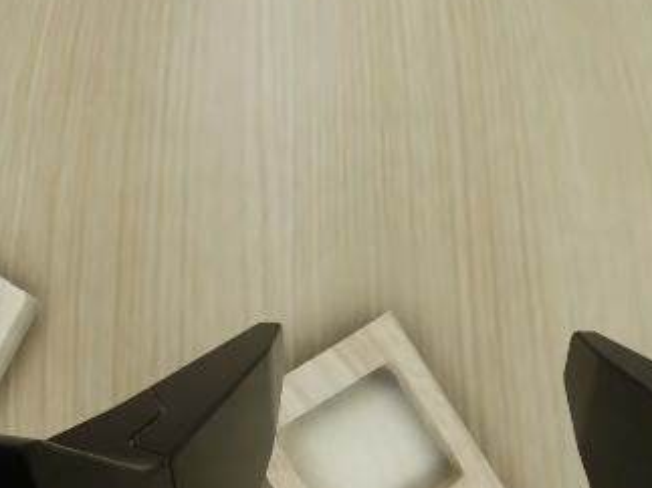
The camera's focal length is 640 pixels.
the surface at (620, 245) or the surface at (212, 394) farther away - the surface at (620, 245)
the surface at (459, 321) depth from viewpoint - 193 millimetres
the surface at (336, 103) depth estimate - 212 millimetres
